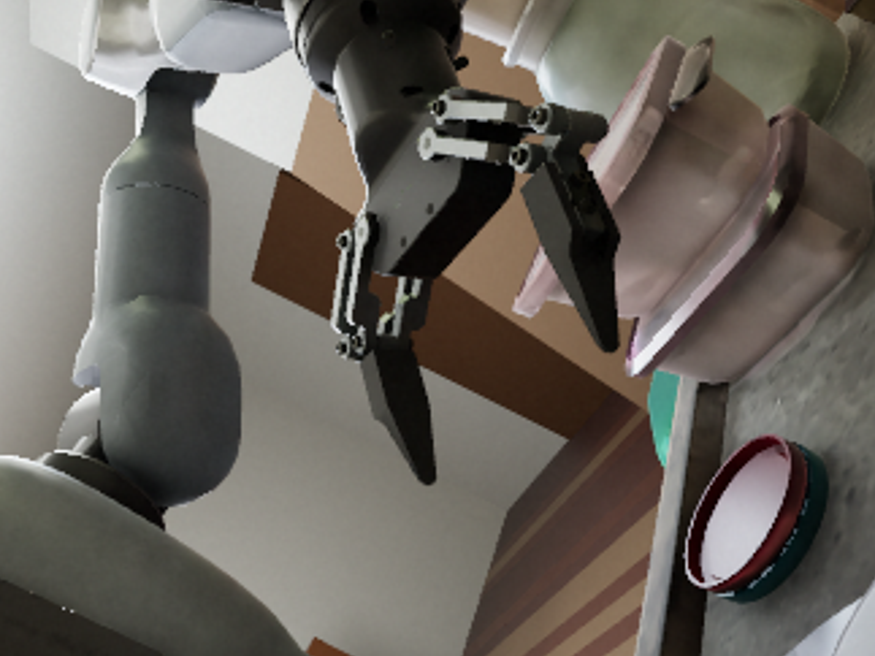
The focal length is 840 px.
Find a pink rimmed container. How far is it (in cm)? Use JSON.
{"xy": [819, 218], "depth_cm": 43.3}
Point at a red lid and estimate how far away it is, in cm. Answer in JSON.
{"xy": [754, 500], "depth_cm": 39.9}
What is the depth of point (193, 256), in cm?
63.9
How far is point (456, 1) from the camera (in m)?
0.346
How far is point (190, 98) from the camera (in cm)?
72.1
